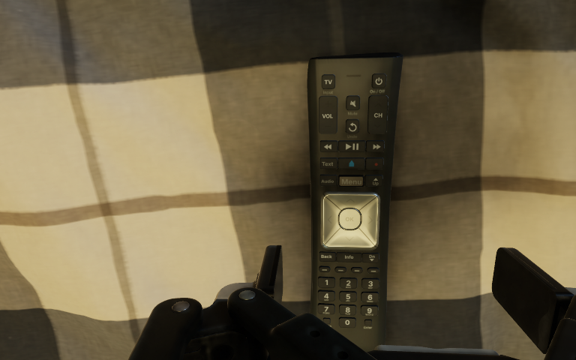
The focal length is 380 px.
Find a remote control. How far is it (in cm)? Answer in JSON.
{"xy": [336, 112], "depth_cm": 20.3}
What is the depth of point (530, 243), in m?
0.227
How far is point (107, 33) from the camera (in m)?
0.217
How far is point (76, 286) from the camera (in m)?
0.245
